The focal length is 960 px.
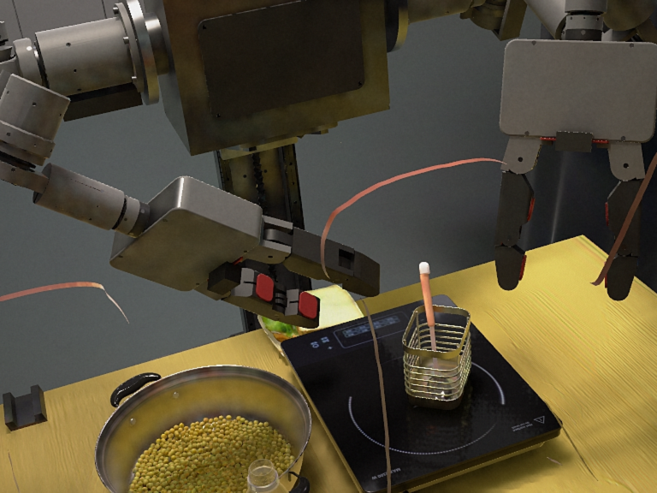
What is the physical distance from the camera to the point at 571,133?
109.8 cm

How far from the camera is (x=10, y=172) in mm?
995

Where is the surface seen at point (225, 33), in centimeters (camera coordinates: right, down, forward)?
(-14.3, -29.4, 132.3)

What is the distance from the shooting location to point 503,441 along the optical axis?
1.199 metres

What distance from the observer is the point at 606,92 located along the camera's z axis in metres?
1.104

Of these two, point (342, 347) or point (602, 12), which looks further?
point (342, 347)

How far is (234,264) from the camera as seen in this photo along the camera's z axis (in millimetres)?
1138

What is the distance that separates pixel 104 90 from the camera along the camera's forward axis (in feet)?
4.522

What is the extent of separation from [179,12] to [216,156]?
44.2cm

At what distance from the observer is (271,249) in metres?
1.107

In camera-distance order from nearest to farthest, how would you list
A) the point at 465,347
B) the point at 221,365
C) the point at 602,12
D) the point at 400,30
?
the point at 602,12 → the point at 465,347 → the point at 221,365 → the point at 400,30

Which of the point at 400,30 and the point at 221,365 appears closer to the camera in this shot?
the point at 221,365

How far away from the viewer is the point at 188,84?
4.404 feet

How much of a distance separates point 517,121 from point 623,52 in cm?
14.0

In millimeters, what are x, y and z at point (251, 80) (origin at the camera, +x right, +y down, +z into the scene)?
(-111, -237, 1369)

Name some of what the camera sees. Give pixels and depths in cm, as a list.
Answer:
- steel pot (283,402): 129.8 cm
- wire basket (454,361): 132.4 cm
- ladle (428,298): 128.1 cm

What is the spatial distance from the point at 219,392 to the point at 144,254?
0.298m

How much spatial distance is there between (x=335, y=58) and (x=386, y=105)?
12.0cm
